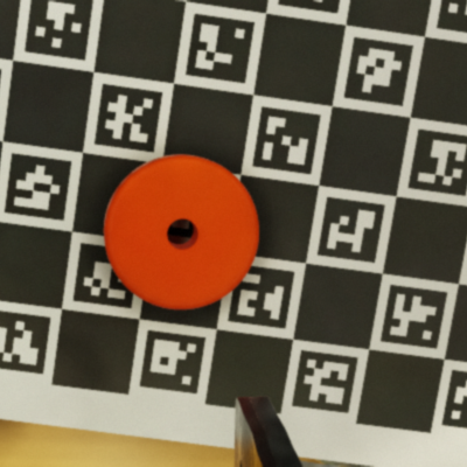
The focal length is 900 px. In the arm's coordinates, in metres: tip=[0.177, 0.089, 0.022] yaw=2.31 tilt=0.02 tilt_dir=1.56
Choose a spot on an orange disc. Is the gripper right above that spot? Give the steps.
Orange disc: at (232, 235)
Going straight down, the gripper lands at: (99, 360)
Gap right in the image ≈ 0.032 m
Gap up in the image ≈ 0.034 m
Image right, in the arm's axes = (cos(yaw), sin(yaw)) = (cos(2.31), sin(2.31)) = (-0.674, 0.739)
Image up, in the arm's axes = (-sin(yaw), cos(yaw)) = (-0.739, -0.674)
Move = gap right × image right + gap up × image up = 0.032 × (-0.674, 0.739) + 0.034 × (-0.739, -0.674) = (-0.047, 0.001) m
Goal = tip + move = (0.177, 0.089) + (-0.047, 0.001) = (0.130, 0.090) m
Length of the move = √((-0.047)² + 0.001²) = 0.047 m
Lined up (within 0.02 m)? 0.047 ≥ 0.02, so no
